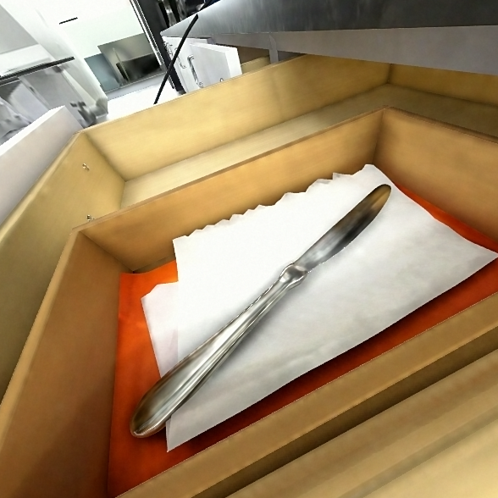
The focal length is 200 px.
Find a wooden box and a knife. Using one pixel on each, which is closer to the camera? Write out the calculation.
Wooden box: pixel (46, 457), depth ≈ 7.3 cm
Knife: pixel (218, 349), depth ≈ 10.9 cm
Depths: 7.3 < 10.9
Answer: wooden box
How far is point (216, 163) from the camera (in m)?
0.291
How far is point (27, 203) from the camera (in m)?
0.144
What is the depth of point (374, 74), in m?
0.335
